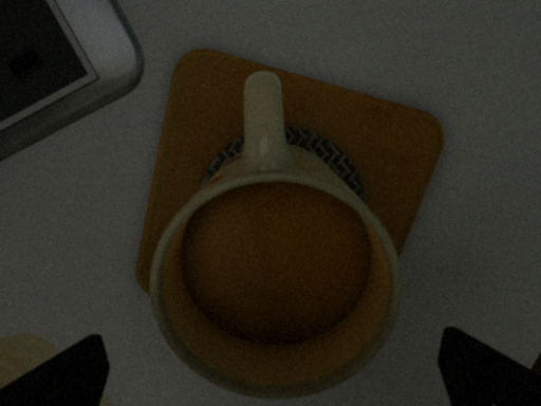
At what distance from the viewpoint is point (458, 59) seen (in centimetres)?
19.1

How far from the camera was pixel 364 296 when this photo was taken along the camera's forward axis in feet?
0.466

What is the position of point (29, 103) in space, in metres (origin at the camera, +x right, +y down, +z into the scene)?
(-0.132, -0.054, 0.196)

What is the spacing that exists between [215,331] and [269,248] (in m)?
0.041

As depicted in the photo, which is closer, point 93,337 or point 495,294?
point 93,337

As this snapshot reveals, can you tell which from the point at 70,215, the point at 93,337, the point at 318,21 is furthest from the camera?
the point at 70,215

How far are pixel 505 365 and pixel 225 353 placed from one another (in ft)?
0.307

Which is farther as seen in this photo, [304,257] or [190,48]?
[190,48]

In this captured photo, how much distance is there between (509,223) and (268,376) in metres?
0.172

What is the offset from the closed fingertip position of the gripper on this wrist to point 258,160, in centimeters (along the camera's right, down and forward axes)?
(-0.4, -5.6, 0.1)

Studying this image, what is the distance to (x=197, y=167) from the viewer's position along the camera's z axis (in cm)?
20.4

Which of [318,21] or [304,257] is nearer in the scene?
[304,257]

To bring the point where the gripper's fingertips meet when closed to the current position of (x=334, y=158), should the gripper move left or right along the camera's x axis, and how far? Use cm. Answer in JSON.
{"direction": "right", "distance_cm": 3.5}

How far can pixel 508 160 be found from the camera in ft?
0.669

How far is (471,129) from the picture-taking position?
0.656 ft

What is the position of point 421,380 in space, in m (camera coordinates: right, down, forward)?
(0.102, 0.120, 0.244)

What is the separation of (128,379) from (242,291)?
0.519 feet

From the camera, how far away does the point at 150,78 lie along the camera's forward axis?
196 millimetres

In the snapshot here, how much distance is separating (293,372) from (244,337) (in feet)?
0.086

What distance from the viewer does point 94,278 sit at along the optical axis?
0.747 ft

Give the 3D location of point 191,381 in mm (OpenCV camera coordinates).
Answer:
(-54, 122, 247)

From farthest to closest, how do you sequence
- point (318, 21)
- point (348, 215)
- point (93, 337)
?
point (318, 21) > point (348, 215) > point (93, 337)

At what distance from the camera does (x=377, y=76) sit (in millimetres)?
193

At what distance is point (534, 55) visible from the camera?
18.9 cm

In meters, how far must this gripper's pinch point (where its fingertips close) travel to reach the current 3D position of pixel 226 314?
0.046

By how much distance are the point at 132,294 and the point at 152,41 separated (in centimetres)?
15.2

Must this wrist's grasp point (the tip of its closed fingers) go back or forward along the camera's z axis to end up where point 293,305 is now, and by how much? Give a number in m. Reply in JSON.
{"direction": "forward", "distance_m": 0.041}
